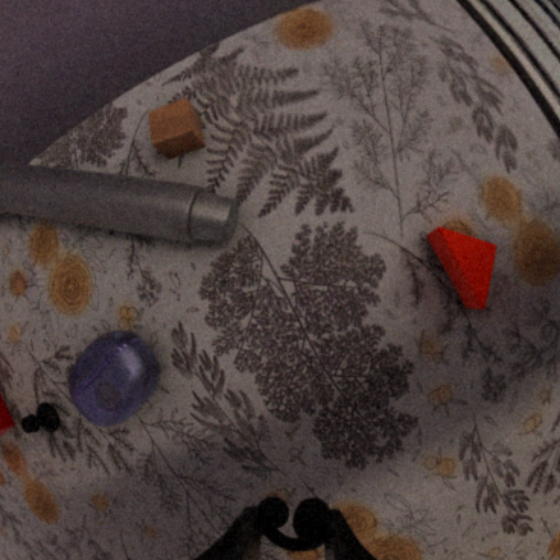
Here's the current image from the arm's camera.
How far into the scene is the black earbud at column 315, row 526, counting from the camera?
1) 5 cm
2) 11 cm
2
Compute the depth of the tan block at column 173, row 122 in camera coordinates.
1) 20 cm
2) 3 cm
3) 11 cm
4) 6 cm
1
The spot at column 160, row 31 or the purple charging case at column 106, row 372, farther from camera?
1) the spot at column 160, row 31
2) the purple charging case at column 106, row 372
1
